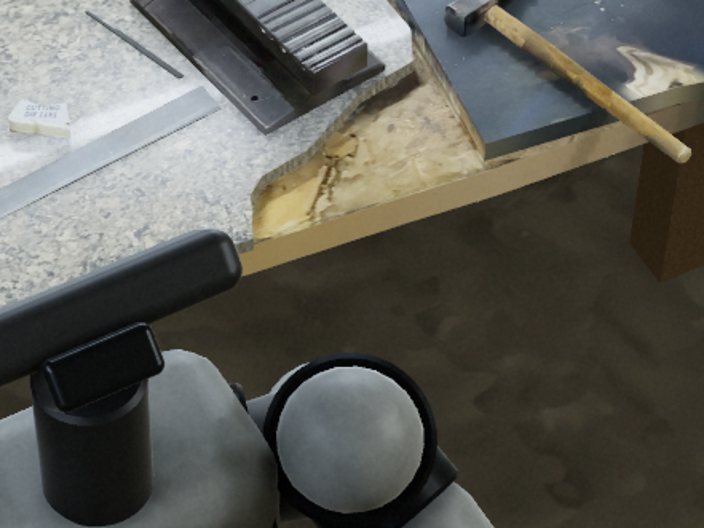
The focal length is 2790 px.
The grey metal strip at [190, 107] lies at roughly 2.3 m from the camera.
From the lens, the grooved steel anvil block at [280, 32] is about 2.2 m away.
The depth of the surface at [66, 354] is 1.4 m.
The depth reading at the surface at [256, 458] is 1.5 m.
